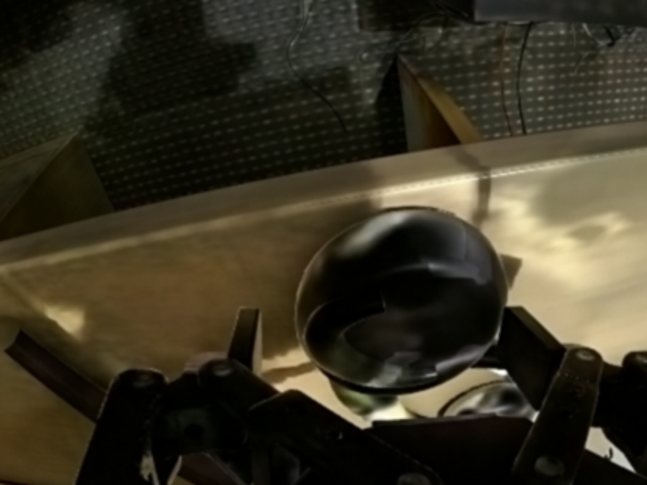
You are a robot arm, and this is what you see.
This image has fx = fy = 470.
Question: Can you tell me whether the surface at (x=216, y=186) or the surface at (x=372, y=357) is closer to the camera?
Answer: surface at (x=372, y=357)

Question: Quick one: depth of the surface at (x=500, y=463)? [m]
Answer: 0.080

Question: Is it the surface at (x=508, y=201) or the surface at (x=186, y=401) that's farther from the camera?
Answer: surface at (x=508, y=201)

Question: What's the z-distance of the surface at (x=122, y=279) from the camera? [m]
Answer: 0.181

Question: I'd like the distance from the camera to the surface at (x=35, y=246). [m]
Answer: 0.183

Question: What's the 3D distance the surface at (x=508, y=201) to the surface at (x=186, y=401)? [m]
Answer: 0.132

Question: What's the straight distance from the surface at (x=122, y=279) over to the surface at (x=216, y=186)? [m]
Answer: 0.864

